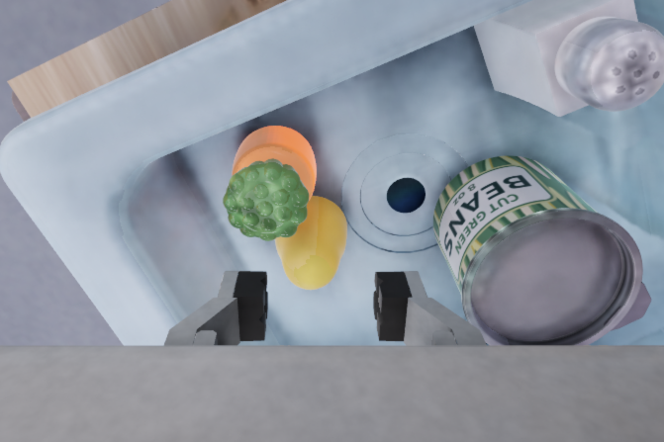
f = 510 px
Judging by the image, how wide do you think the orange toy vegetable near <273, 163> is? 1.3 in
